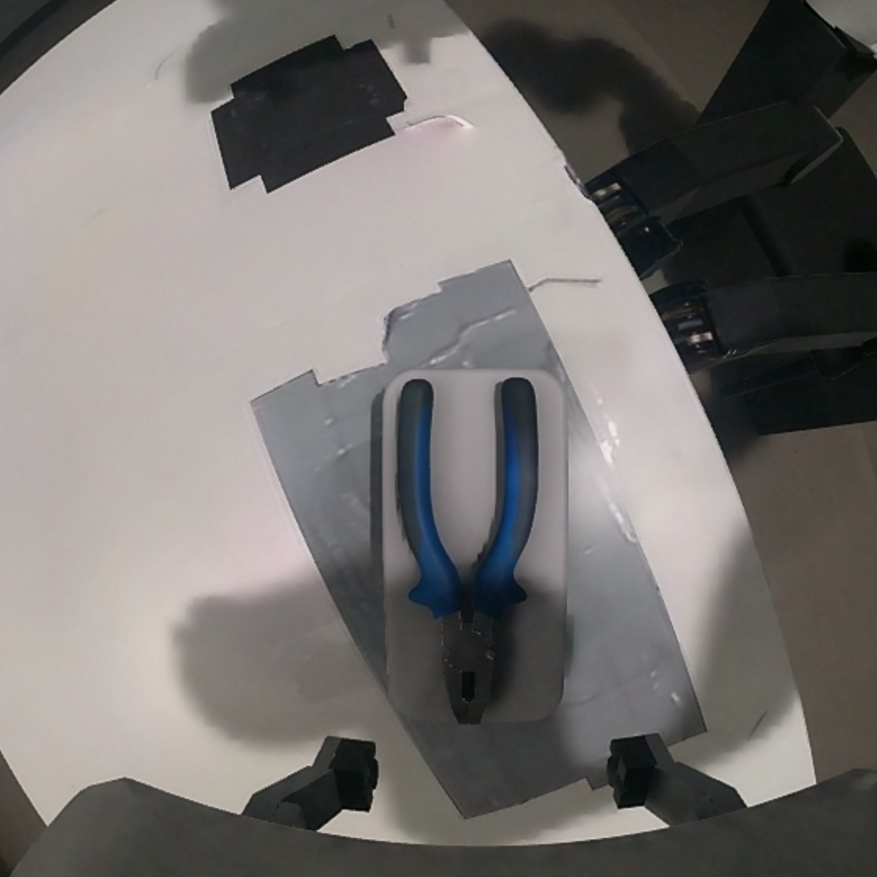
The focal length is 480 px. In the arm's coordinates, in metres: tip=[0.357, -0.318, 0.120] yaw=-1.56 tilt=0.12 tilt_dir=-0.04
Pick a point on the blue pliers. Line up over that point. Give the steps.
Blue pliers: pixel (519, 508)
Where the gripper would land: (489, 680)
Error right in the picture ~ 0.011 m
Error up in the picture ~ 0.074 m
Picture right, in the arm's axes = (cos(yaw), sin(yaw)) = (cos(-1.56), sin(-1.56)) = (0.011, -1.000)
Picture up, in the arm's axes = (-sin(yaw), cos(yaw)) = (1.000, 0.011)
Move = error right * picture right + error up * picture up = 0.011 * (0.011, -1.000) + 0.074 * (1.000, 0.011) = (0.074, -0.010) m
New position = tip + move = (0.357, -0.318) + (0.074, -0.010) = (0.431, -0.328) m
Distance to move = sqrt(0.074**2 + (-0.010)**2) = 0.075 m
Already lined up (within 0.02 m)? 0.075 >= 0.02, so no
